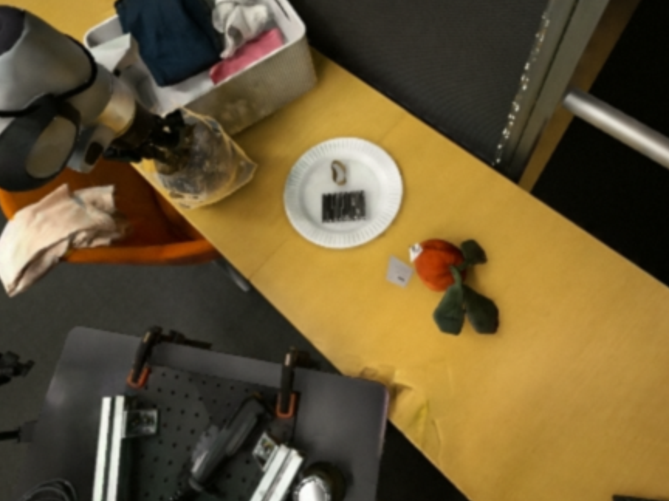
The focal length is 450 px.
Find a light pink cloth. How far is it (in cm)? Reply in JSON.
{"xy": [102, 223], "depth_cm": 95.1}
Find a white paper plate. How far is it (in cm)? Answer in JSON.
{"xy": [386, 200], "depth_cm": 84.4}
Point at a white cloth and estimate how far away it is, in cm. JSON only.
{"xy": [253, 19], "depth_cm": 96.7}
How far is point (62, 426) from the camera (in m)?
0.787
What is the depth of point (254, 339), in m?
1.560
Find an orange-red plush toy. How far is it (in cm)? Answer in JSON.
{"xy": [439, 255], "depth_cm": 72.9}
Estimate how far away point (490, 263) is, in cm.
78.3
